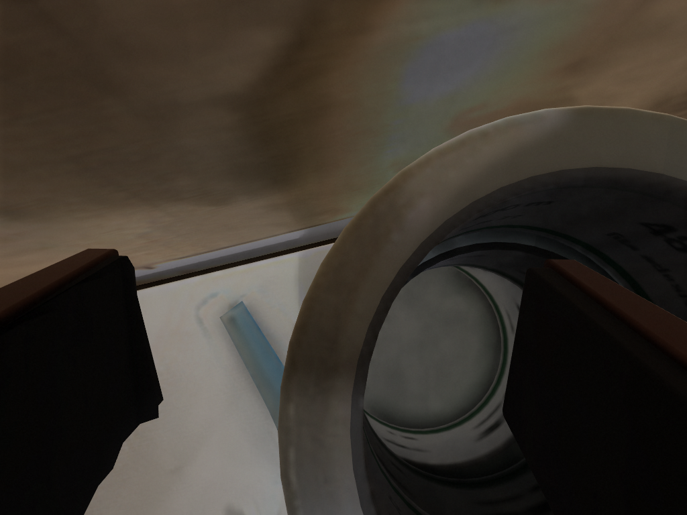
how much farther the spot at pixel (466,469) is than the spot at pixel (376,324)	85 mm.
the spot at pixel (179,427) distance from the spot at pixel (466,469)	133 mm.
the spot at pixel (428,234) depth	69 mm.
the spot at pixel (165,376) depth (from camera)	204 mm.
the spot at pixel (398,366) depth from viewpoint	203 mm.
